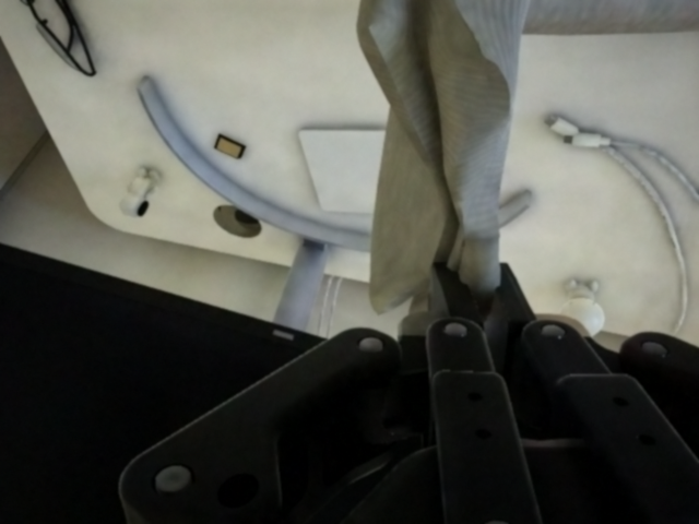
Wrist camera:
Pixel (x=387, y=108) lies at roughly 56 cm from the camera.
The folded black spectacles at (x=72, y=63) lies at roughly 58 cm from the camera.
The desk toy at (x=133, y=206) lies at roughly 68 cm from the camera.
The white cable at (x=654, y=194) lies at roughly 56 cm from the camera.
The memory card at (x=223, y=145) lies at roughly 65 cm from the camera.
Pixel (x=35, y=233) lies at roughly 88 cm from the camera.
